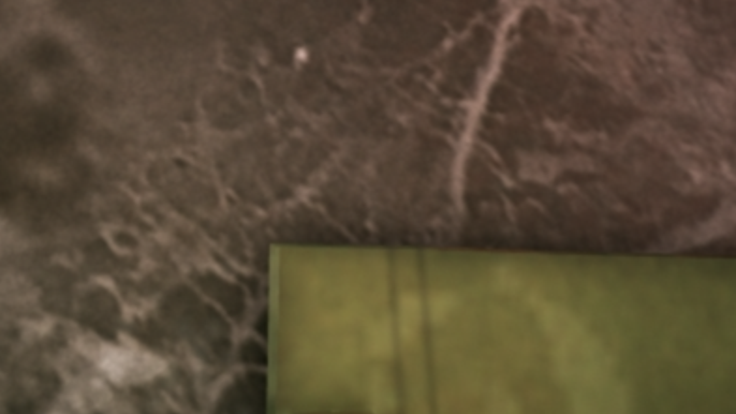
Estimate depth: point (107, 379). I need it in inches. Depth: 5.2 in.
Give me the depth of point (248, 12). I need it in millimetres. Looks like 150 mm.
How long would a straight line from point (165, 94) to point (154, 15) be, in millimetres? Somewhere around 13 mm.
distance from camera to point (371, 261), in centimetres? Approximately 12.6 cm.
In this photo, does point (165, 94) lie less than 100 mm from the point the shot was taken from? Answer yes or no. No.
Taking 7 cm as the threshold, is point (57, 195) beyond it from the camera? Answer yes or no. Yes.
